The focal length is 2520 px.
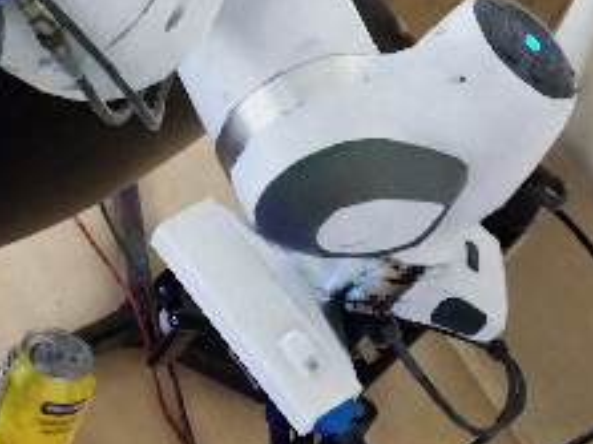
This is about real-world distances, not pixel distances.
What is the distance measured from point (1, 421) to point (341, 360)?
0.49m

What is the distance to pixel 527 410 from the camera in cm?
206.2

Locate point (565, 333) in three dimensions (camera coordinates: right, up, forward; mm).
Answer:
(228, -95, 2166)

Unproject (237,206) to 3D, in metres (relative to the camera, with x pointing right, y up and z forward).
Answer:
(-0.050, 0.014, 2.168)

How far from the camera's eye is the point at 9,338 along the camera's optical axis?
75.69 inches

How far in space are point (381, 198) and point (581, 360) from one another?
0.96 meters

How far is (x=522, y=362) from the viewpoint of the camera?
211.1 centimetres

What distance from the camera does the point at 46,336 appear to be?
174.9cm

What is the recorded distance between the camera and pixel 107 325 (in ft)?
6.39

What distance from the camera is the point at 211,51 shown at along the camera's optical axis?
1.24 meters

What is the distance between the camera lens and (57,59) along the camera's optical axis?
962mm

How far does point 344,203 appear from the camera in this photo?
1209mm

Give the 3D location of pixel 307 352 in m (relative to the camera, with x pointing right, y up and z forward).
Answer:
(0.005, -0.067, 1.294)

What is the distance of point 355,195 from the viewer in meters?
1.21
